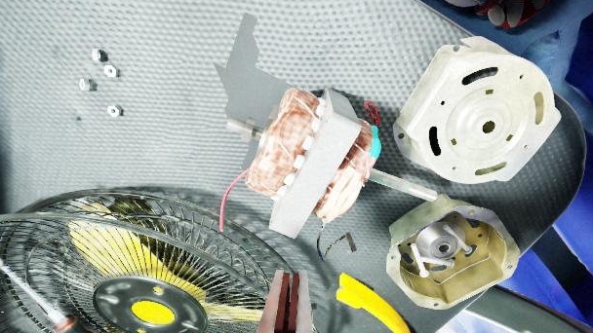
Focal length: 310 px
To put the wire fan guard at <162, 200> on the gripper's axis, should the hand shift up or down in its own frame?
up
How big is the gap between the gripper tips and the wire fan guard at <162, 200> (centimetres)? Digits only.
11.4
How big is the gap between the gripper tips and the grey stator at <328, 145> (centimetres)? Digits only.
7.6
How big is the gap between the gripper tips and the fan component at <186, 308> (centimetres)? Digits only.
17.1
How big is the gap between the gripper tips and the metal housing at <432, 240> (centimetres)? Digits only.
16.2
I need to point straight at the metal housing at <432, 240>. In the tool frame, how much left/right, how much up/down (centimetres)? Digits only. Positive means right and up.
11.5, -2.0
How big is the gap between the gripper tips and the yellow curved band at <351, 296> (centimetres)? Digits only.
14.4
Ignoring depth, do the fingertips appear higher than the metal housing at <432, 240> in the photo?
no
